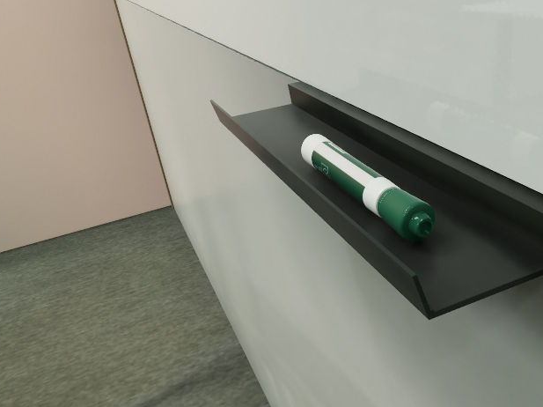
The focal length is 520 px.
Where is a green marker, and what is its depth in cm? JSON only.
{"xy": [418, 223], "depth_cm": 22.5}
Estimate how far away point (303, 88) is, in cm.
43.7
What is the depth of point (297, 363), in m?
0.838
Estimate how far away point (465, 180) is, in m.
0.259
